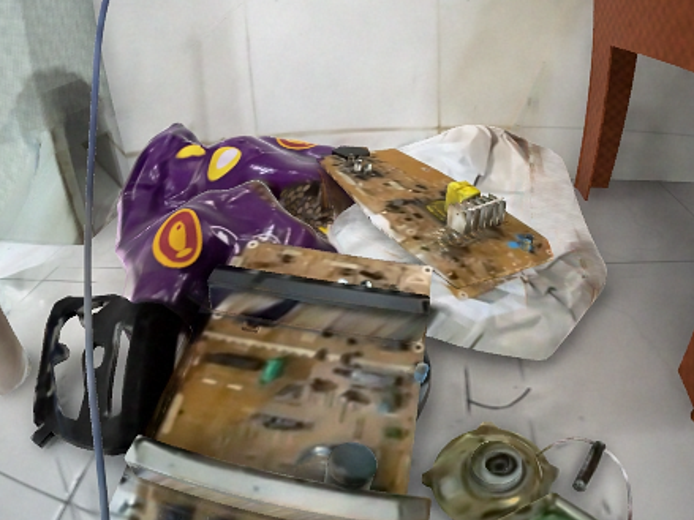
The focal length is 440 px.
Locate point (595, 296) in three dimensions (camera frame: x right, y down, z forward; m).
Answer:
(0.263, 0.040, 0.410)

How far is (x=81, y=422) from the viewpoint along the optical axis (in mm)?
316

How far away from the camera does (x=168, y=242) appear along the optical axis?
15.33 inches

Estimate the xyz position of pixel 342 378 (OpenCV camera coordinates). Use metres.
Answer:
(-0.004, 0.088, 0.317)

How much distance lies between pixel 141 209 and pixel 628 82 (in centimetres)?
76.3

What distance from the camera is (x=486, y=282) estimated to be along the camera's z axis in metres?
0.400

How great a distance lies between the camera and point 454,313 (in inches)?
14.58

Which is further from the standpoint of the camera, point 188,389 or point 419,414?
point 419,414

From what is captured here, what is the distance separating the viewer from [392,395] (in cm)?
30.7

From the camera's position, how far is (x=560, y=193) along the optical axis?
537mm

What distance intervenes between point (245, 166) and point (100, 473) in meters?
0.426

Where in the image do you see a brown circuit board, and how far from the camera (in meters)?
(470, 245), 0.420 meters

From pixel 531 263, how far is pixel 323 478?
27.5 cm

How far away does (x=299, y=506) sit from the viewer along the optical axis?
0.227 meters

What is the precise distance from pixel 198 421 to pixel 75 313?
20.9 cm

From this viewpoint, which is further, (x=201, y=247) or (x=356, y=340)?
(x=201, y=247)

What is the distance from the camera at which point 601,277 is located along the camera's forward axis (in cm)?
42.2
